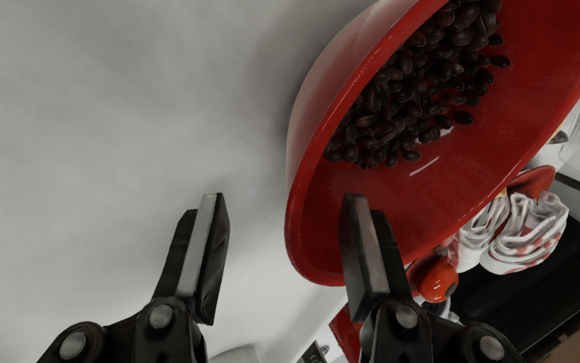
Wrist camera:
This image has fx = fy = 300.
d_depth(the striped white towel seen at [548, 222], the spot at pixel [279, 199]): 14.1 cm.
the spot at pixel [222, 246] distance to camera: 9.7 cm.
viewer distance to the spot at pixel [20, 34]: 8.1 cm.
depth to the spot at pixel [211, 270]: 8.7 cm.
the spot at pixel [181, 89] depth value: 11.2 cm.
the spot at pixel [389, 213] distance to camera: 19.6 cm.
